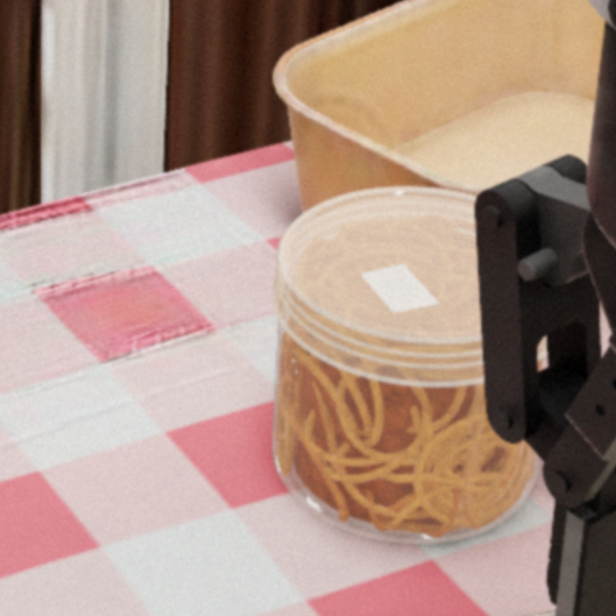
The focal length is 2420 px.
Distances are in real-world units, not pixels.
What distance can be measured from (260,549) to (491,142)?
0.790 ft

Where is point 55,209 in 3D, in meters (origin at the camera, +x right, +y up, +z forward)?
(-0.085, 0.033, 0.813)

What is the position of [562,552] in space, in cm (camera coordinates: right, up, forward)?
(5.5, -5.3, 52.8)

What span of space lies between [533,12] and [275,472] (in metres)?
0.26

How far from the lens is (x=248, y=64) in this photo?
114.7cm

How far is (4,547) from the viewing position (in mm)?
662

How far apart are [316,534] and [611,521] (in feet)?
0.54

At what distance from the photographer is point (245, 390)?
73.1 centimetres

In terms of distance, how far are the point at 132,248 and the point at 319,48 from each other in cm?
9.2

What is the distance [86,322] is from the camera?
75.7 cm

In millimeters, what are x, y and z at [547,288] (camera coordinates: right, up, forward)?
(51, 4, 513)

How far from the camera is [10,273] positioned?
77.8 cm

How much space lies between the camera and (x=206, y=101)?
3.731 ft

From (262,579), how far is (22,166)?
470 mm

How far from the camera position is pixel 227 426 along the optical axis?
2.345 ft

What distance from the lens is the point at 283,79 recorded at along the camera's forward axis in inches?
30.81

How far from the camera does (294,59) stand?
2.619ft

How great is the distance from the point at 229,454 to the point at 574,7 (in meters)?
0.26
